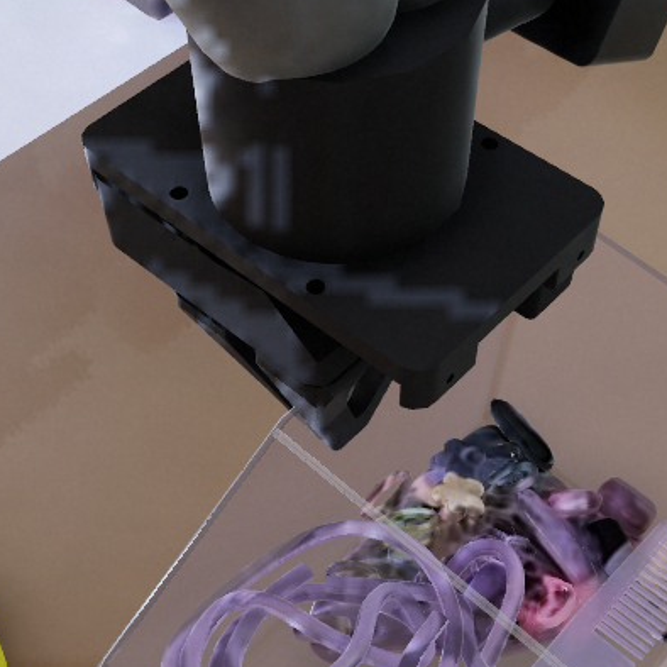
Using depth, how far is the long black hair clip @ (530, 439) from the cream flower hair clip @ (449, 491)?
Approximately 45 millimetres
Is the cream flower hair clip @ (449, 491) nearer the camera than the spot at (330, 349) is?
No
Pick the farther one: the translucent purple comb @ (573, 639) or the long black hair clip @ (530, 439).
The long black hair clip
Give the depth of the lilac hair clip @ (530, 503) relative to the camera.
Approximately 386 millimetres
